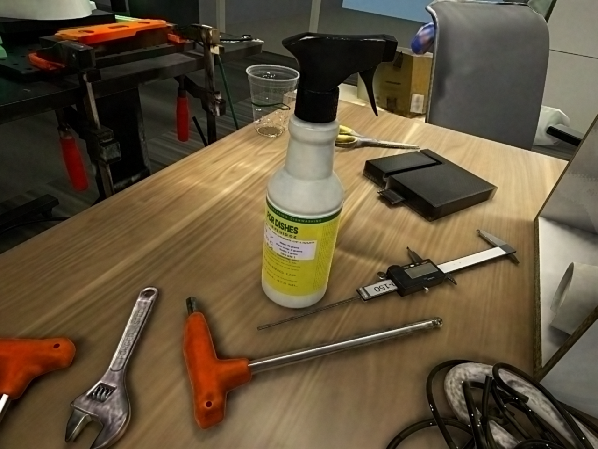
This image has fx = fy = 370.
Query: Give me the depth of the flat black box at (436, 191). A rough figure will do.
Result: 21 in
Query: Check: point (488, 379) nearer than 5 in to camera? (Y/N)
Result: N
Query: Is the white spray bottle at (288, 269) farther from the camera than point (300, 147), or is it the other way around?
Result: The white spray bottle at (288, 269)
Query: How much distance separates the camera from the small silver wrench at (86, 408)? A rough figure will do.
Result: 10 in
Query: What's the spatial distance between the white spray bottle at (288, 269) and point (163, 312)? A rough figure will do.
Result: 5 in
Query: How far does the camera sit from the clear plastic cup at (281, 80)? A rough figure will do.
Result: 24 in
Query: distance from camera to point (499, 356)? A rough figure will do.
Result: 14 in
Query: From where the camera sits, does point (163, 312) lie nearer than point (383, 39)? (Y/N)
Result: N
